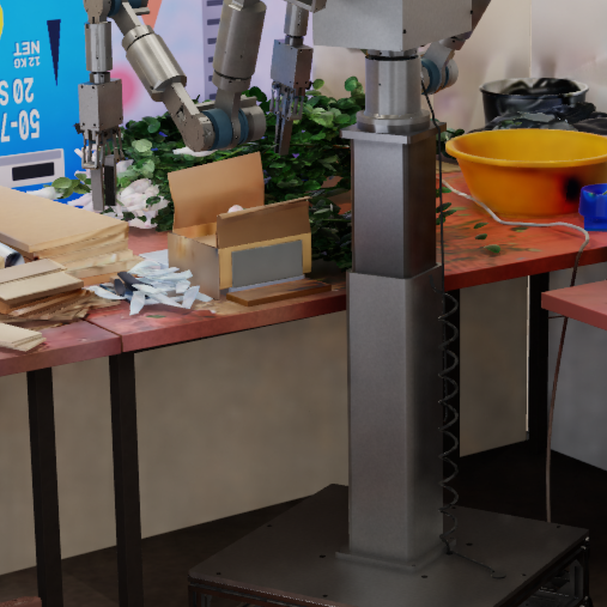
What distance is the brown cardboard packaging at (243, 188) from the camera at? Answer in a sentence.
From where the picture was taken, the brown cardboard packaging at (243, 188) is about 4.42 m away.
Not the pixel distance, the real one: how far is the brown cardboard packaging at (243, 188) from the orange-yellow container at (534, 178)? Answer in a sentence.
Measured point to point, the brown cardboard packaging at (243, 188) and the orange-yellow container at (534, 178) are 0.74 m apart.
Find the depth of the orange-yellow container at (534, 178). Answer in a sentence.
The distance between the camera and the orange-yellow container at (534, 178) comes out to 4.83 m.
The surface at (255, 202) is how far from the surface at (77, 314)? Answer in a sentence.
distance from the surface at (77, 314) to the surface at (255, 202) is roughly 0.49 m
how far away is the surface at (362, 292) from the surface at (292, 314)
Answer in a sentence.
The distance of the surface at (292, 314) from the surface at (362, 292) is about 0.15 m.
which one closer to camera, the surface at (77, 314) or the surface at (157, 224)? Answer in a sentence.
Of the two, the surface at (77, 314) and the surface at (157, 224), the one nearest the camera is the surface at (77, 314).
